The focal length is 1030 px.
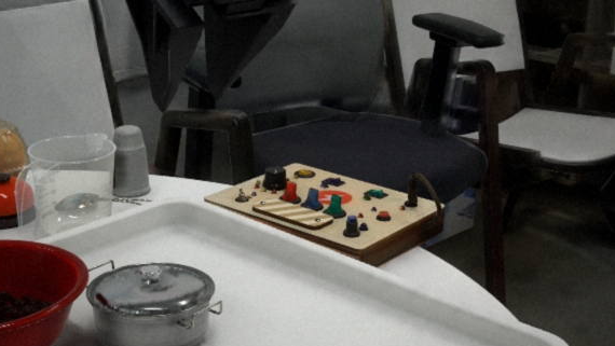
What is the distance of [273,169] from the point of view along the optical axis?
3.467ft

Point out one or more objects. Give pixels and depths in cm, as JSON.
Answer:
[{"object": "steel pot", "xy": [186, 332], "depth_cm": 77.4}, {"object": "clear measuring cup", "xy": [73, 179], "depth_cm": 95.4}]

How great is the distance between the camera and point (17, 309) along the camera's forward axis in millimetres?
793

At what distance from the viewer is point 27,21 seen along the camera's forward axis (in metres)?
1.921

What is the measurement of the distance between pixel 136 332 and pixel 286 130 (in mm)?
1533

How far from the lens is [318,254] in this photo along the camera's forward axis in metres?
0.904

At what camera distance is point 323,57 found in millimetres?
2241

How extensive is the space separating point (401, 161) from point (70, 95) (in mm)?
668

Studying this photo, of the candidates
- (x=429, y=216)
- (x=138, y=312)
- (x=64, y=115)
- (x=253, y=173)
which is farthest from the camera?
(x=64, y=115)

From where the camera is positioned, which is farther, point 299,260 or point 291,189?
point 291,189

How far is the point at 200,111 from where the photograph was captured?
6.099 ft

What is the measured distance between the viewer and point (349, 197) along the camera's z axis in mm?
1038

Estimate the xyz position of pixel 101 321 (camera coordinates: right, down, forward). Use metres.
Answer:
(-0.154, 0.112, 0.774)

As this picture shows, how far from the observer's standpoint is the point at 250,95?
2198mm

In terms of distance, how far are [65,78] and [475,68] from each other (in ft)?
2.815

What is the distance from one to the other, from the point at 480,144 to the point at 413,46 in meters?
0.412

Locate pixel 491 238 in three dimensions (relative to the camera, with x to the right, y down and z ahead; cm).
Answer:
(40.3, 14.4, 226.8)

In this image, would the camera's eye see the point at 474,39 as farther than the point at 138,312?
Yes
